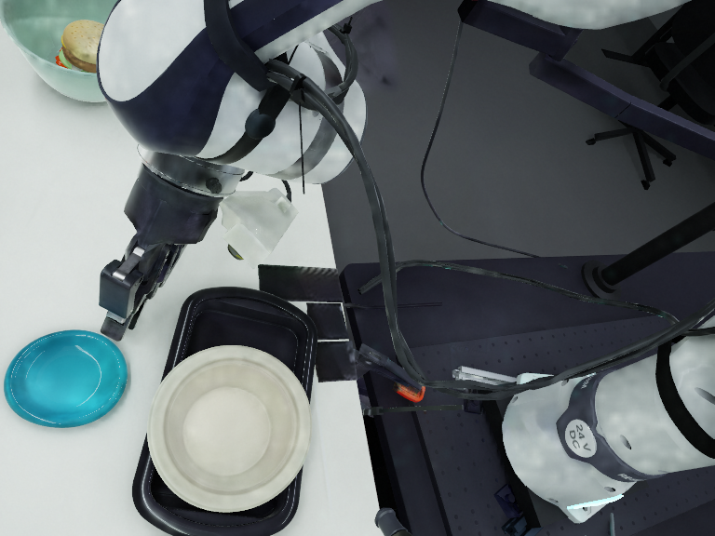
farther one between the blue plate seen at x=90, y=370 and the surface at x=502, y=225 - the surface at x=502, y=225
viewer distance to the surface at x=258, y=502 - 47 cm
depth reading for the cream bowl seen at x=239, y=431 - 53 cm
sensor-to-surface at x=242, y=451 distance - 52 cm
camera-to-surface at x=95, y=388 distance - 50 cm
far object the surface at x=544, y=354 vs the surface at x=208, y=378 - the surface at x=544, y=354
